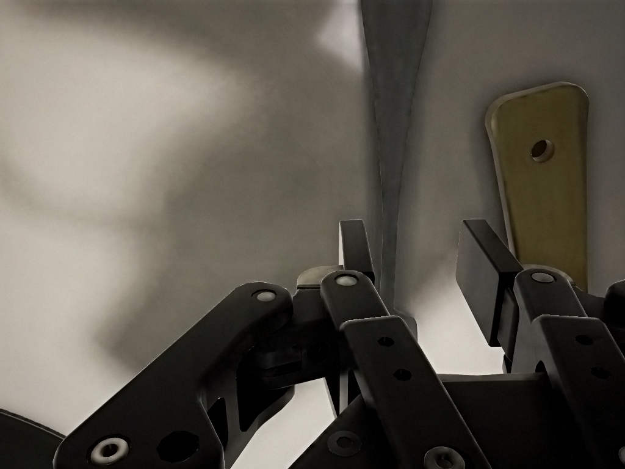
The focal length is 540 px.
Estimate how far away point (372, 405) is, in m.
0.08
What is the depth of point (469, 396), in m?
0.09
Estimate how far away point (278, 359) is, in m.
0.12
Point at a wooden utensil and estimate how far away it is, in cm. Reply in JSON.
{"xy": [544, 192], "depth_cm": 18.4}
